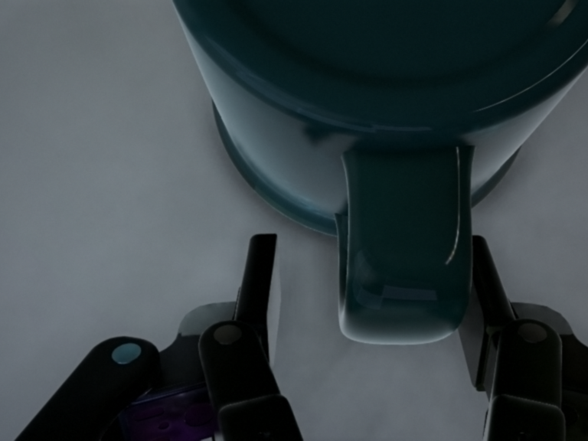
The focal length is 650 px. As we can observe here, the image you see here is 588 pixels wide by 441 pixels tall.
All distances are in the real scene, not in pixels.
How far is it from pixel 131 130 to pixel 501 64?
0.137m

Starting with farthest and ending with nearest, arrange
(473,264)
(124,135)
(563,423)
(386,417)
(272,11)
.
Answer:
1. (124,135)
2. (386,417)
3. (473,264)
4. (272,11)
5. (563,423)

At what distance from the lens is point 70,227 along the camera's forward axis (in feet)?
0.705

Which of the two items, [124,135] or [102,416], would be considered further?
[124,135]

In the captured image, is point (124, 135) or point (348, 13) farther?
point (124, 135)

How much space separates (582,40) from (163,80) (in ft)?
0.471

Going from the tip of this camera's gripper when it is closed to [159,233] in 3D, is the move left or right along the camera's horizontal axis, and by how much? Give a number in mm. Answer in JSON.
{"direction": "left", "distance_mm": 62}

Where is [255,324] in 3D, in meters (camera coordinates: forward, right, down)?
(0.138, -0.008, 0.022)

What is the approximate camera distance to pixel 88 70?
0.225 meters

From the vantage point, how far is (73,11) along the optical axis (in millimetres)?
230

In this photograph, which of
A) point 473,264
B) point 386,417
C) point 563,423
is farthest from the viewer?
point 386,417

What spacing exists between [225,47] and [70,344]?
0.125 meters

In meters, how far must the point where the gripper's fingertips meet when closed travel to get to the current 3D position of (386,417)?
0.055

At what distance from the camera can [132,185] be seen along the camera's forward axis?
216 mm

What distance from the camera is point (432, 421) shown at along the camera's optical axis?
0.197 metres

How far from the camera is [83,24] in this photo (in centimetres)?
22.9

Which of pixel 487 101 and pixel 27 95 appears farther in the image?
pixel 27 95

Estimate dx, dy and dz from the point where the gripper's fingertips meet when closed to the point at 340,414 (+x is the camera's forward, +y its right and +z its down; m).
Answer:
(0.023, -0.005, 0.049)

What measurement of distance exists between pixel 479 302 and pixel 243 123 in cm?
6.6

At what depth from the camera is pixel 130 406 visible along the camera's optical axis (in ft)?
0.406

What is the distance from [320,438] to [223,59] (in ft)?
0.406

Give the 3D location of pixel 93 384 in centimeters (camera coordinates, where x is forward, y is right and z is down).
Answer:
(12.0, -3.6, 3.0)

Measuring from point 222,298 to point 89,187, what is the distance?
0.187 ft

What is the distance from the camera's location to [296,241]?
8.26 inches

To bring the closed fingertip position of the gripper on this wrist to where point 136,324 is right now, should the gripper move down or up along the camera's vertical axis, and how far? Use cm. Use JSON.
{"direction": "down", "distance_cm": 2.2}

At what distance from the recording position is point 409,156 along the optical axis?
0.126 m

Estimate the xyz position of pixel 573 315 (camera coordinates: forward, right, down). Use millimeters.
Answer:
(201, 87, 30)
